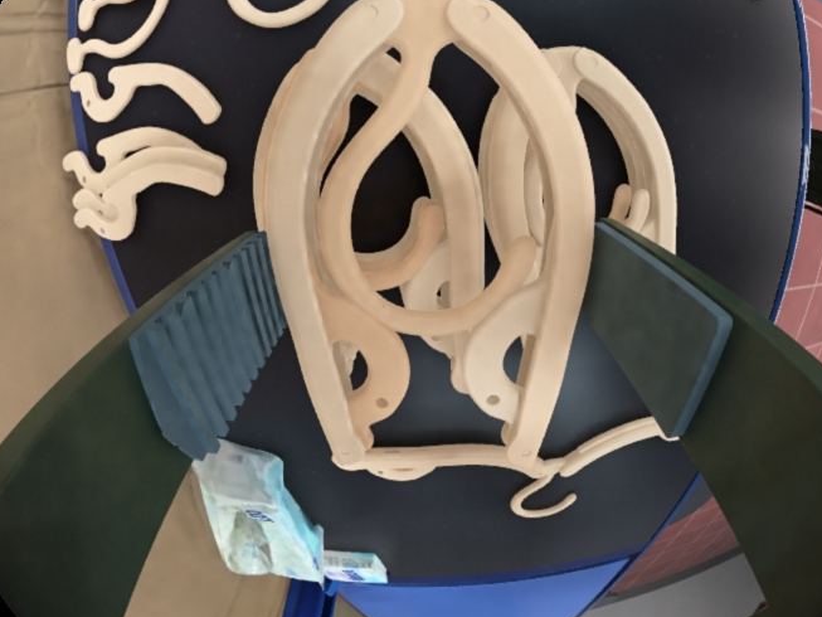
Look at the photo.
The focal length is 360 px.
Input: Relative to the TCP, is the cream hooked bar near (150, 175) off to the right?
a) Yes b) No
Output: b)
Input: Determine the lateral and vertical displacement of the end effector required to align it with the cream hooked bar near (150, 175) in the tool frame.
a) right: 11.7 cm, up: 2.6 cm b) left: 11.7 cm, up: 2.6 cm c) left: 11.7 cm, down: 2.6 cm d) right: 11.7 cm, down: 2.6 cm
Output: b)
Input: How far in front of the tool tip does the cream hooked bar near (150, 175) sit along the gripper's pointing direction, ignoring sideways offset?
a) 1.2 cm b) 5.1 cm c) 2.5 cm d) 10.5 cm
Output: b)
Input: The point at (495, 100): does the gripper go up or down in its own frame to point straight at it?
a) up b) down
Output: a)
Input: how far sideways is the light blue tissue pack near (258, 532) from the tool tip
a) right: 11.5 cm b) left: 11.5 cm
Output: b)
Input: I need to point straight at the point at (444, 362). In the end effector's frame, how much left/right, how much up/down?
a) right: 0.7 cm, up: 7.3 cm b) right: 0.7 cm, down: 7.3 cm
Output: b)
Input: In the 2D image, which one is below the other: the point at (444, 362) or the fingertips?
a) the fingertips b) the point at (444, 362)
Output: b)
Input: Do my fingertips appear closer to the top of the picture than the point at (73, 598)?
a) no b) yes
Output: b)
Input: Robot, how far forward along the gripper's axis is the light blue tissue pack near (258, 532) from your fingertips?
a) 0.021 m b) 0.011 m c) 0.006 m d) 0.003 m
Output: a)
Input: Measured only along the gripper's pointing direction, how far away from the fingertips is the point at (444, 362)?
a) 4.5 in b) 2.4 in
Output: b)
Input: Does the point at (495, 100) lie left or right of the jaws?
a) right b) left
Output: a)
